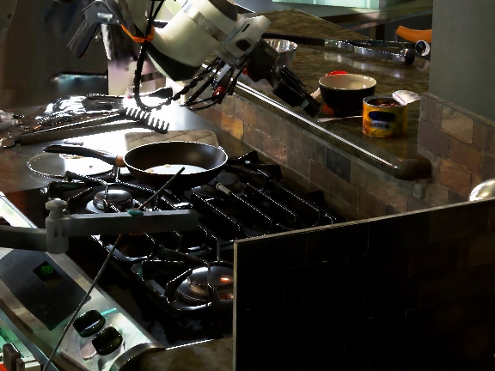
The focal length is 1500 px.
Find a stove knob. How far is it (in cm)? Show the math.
Position in the image: (106, 346)
Edge pixels: (96, 352), (117, 331)
Size in pixels = sqrt((117 - 96)**2 + (352 - 331)**2) = 30 px
Actual size ~ 4.6 cm
Depth = focal length * actual size / size in pixels = 1500 * 4.6 / 30 = 230.0 cm
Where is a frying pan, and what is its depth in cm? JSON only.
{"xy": [213, 163], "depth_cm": 295.3}
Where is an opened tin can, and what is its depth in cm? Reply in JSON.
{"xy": [372, 123], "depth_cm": 280.2}
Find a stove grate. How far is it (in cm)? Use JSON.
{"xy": [50, 191], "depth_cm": 287.5}
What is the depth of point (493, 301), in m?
2.214
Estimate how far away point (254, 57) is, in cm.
282.5
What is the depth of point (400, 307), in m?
2.128
